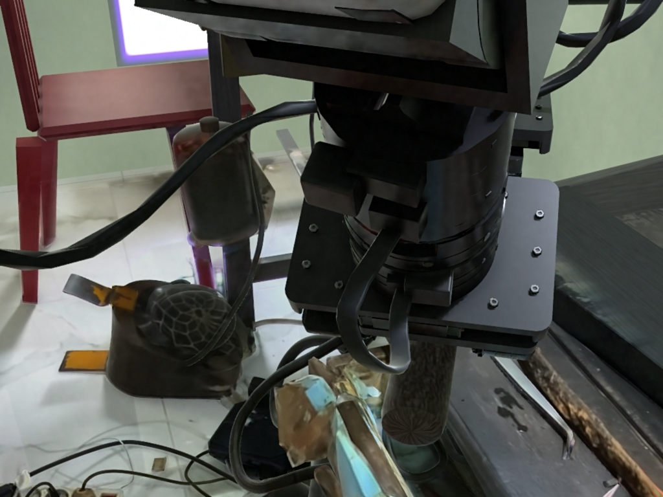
The dark red seat @ <145, 88> and the tweezers @ <524, 383>: which one is nearer to the camera?
The tweezers.

The spot at <426, 47> and the dark hose @ <327, 345>: which one is nearer to the camera?
The spot at <426, 47>.

The spot at <226, 343> and the spot at <494, 104>: which one is nearer to the camera?
The spot at <494, 104>.

The spot at <371, 245> and the spot at <218, 310>: which one is nearer to the camera?
The spot at <371, 245>.

The spot at <314, 454> and the spot at <389, 428>: which one is nearer to the camera?
The spot at <389, 428>.

